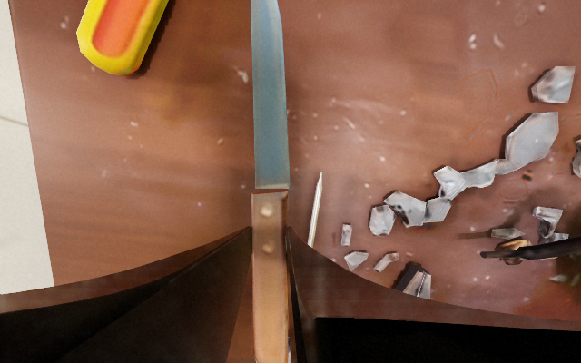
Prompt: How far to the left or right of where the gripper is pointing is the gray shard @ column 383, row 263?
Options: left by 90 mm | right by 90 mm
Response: right by 90 mm

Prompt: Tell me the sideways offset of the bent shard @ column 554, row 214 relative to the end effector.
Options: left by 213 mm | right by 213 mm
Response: right by 213 mm

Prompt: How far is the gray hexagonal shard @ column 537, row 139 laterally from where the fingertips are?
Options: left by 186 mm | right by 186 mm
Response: right by 186 mm

